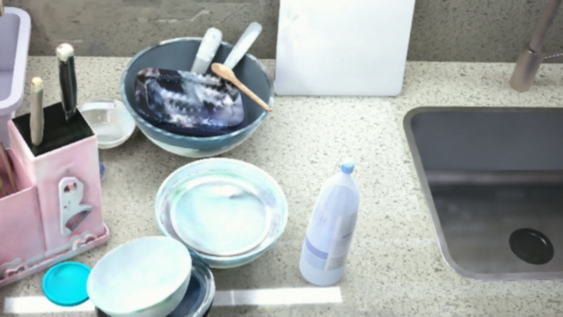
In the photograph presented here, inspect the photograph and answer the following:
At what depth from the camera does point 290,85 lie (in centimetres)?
164.6

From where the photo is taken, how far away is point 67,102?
1.19 metres

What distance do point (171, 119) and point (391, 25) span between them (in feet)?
1.52

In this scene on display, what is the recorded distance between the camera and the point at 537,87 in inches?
69.56

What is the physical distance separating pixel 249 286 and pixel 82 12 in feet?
2.01

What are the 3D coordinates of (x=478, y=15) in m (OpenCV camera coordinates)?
(0.386, -0.281, 1.710)

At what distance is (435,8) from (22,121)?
0.84 metres

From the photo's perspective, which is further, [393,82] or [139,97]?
[393,82]

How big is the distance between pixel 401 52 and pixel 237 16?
31.6 cm

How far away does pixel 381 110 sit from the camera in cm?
166.3

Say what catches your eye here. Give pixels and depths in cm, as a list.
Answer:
- small blue lid (68,281): 130.7 cm
- pale bowl (125,277): 125.6 cm
- large black knife (66,72): 115.1 cm
- white spatula (232,61): 155.5 cm
- light teal bowl (162,193): 135.9 cm
- white peeler (69,200): 125.1 cm

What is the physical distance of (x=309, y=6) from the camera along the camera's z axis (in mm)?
1569

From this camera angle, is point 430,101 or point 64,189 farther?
point 430,101

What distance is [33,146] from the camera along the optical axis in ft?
3.86

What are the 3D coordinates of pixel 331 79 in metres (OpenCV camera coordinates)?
(0.094, -0.149, 1.652)

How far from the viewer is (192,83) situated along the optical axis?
4.955 feet

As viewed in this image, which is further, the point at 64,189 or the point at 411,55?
the point at 411,55

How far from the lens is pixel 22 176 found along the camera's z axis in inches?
49.16
